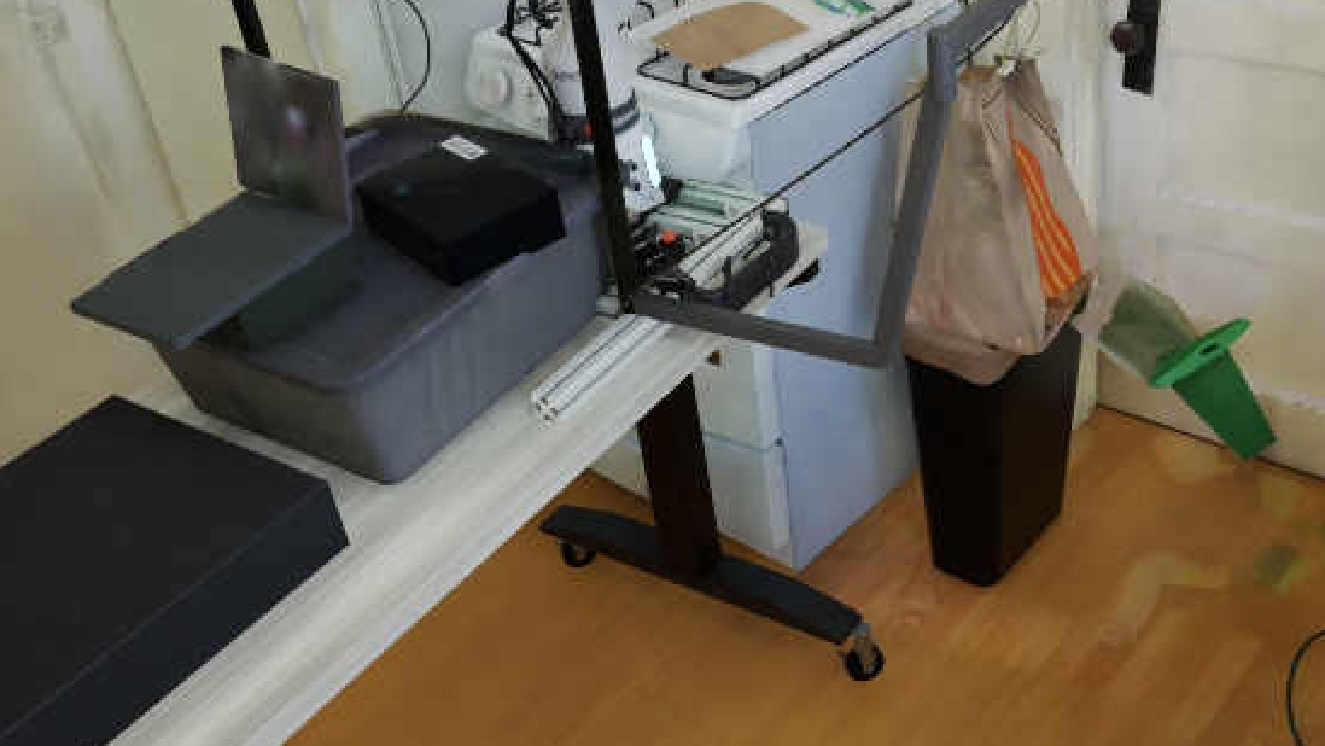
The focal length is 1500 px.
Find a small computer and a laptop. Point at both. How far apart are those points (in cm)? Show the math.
Small computer: at (459, 230), depth: about 162.3 cm
Laptop: at (232, 264), depth: about 160.0 cm
Gap across the image: about 24.1 cm
Depth gap = 162.3 - 160.0 = 2.3 cm
Straight-line distance = sqrt(gap across the image^2 + depth gap^2) = sqrt(24.1^2 + 2.3^2) = 24.2 cm
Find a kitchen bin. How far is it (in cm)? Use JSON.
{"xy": [973, 505], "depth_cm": 252.2}
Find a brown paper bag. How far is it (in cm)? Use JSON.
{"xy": [725, 25], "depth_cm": 230.4}
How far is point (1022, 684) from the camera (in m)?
2.458
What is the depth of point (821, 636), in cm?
242.3
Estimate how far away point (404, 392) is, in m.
1.611
